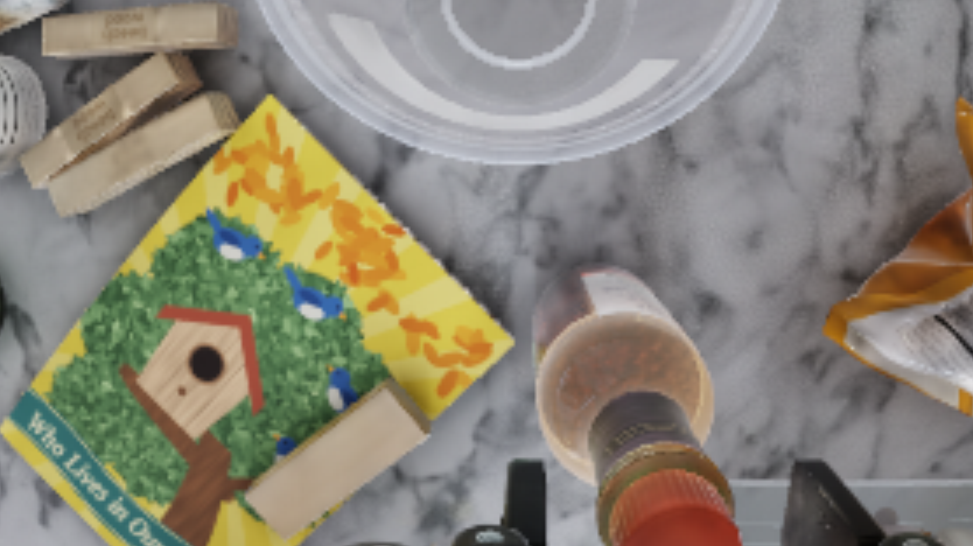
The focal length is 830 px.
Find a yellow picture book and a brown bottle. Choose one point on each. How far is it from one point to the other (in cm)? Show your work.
Yellow picture book: at (236, 341), depth ≈ 30.2 cm
Brown bottle: at (589, 393), depth ≈ 20.3 cm
Difference across the image ≈ 12.9 cm
Depth difference = 30.2 − 20.3 = 9.9 cm
Distance = √(difference across the image² + depth difference²) = √(12.9² + 9.9²) = 16.3 cm
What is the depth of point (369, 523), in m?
0.328
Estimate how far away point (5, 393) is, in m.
0.312
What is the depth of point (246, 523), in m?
0.317
